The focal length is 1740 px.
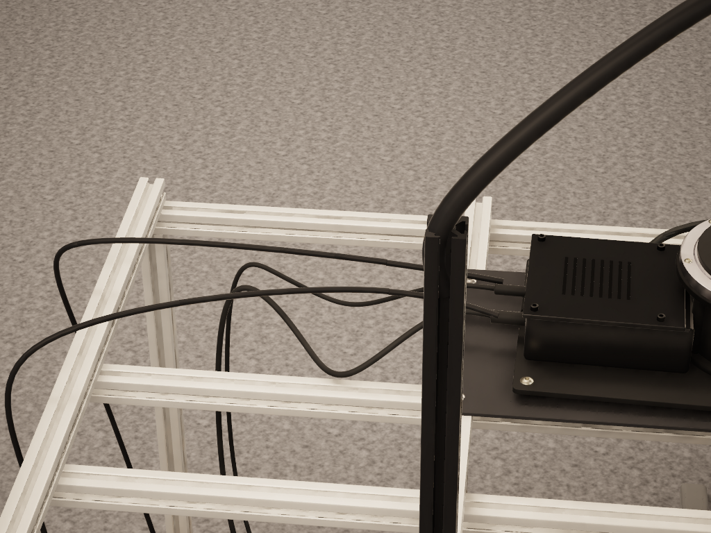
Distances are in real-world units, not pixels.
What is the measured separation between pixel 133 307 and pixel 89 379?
1.160 meters

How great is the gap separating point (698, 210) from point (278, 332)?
2.163ft

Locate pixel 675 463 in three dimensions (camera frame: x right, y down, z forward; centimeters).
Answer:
(37.8, 23.3, 204.5)

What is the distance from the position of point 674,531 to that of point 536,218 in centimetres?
144.4

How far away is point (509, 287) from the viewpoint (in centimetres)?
118.1

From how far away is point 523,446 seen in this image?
2.072m

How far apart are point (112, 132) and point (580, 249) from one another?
1613 mm

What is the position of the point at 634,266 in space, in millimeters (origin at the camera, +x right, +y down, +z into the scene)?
(187, 0, 1162)

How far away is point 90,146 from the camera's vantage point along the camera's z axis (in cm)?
265.4

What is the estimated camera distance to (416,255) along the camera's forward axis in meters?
2.406

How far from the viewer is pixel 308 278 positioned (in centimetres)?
236.2

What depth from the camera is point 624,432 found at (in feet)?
3.783

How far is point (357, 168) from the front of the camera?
102.20 inches

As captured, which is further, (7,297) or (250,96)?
(250,96)

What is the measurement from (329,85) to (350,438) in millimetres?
880

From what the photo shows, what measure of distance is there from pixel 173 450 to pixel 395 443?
62.5 centimetres

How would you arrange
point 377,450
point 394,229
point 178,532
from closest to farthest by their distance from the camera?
point 394,229, point 178,532, point 377,450

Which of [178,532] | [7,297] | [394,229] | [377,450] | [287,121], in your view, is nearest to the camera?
[394,229]

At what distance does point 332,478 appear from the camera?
79.82 inches

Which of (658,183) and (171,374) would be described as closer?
(171,374)

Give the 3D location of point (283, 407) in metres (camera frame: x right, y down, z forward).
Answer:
(-0.049, 0.096, 1.176)

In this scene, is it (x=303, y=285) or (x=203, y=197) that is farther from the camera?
(x=203, y=197)

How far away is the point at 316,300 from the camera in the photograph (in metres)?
2.319
